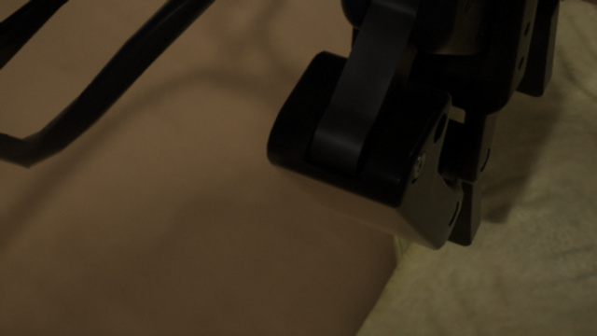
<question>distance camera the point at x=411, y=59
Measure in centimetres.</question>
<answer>28.6 cm</answer>
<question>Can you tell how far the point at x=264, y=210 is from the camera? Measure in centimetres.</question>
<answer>46.5 cm</answer>
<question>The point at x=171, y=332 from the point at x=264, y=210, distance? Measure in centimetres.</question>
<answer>4.7 cm</answer>
